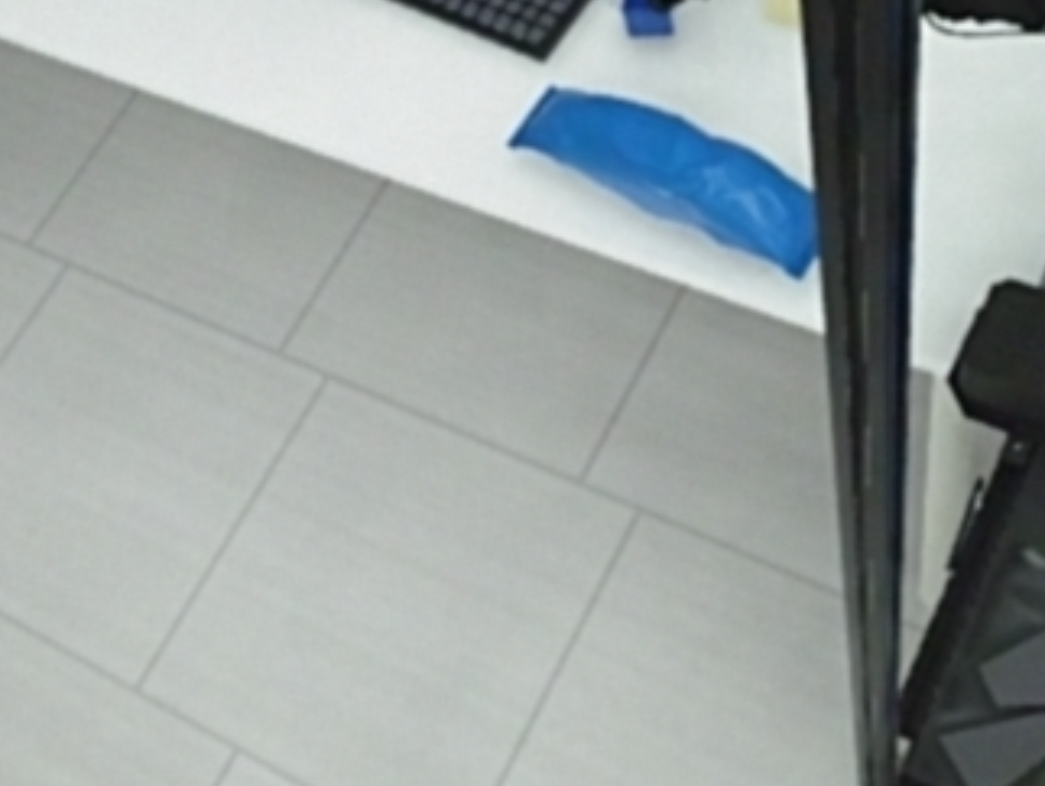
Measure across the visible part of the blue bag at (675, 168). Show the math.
True size: about 9.2 cm
Opposite edges: (653, 217), (697, 123)
Size in pixels = sqrt((697 - 653)^2 + (217 - 123)^2) = 104 px
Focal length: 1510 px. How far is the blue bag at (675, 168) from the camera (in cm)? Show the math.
Depth = focal length * true size / size in pixels = 1510 * 9.2 / 104 = 133.6 cm
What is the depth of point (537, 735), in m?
1.85
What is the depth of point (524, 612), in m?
1.93
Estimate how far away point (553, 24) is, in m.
1.42
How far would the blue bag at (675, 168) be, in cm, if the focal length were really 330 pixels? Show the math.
Depth = focal length * true size / size in pixels = 330 * 9.2 / 104 = 29.2 cm
